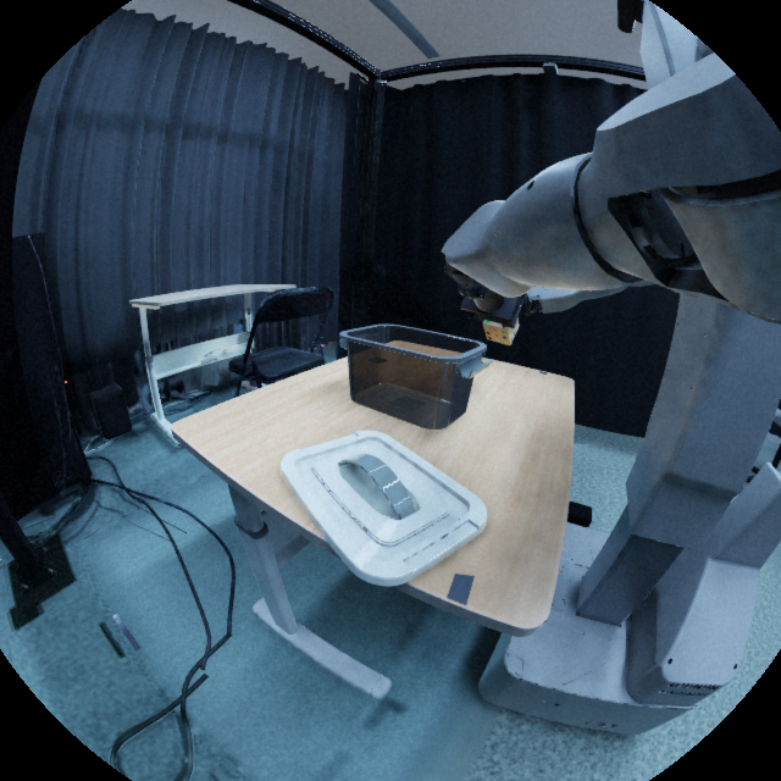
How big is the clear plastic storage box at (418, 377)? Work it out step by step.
Actual size ≈ 21.7 cm
Edges: (347, 364), (470, 388)
Apparent size = √((470 − 347)² + (388 − 364)²) = 125 px
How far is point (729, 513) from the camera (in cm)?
33.7
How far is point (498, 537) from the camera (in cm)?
30.3
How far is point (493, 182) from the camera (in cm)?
142.2
